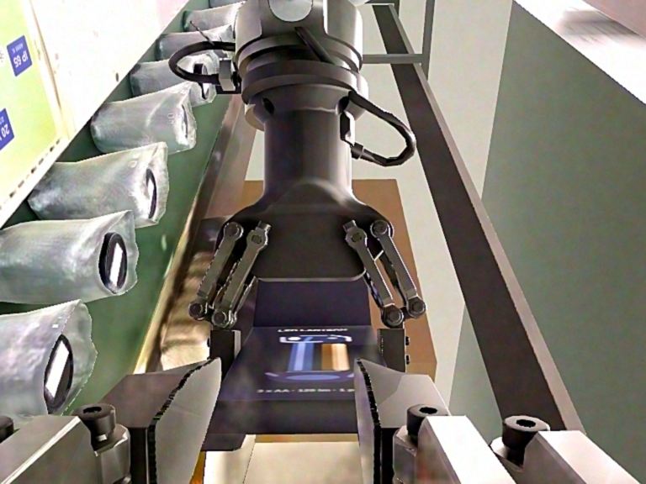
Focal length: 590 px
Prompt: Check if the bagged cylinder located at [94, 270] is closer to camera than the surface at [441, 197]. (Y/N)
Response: Y

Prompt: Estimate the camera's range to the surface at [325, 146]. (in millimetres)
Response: 313

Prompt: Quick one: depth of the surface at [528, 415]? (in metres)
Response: 1.017

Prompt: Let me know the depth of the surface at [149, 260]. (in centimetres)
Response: 113.1

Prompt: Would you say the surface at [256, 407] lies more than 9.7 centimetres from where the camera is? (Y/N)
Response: Y

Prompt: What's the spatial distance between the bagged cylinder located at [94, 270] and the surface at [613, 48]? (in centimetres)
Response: 63.0

